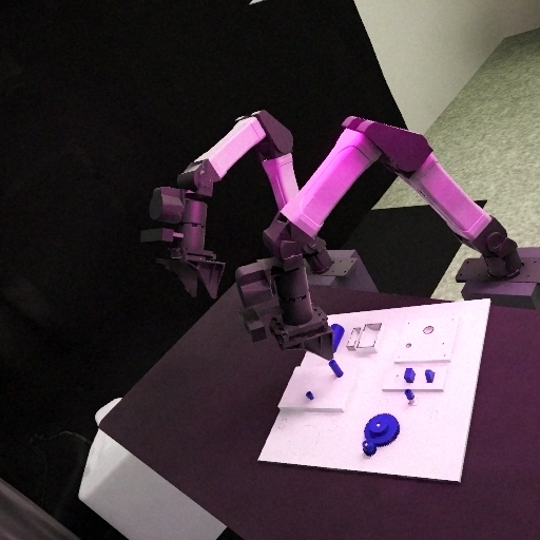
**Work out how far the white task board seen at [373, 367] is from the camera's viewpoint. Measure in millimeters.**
That's 1034 mm.

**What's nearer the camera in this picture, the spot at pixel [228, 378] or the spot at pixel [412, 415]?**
Should be the spot at pixel [412, 415].

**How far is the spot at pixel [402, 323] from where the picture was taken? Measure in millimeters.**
About 1089 mm.

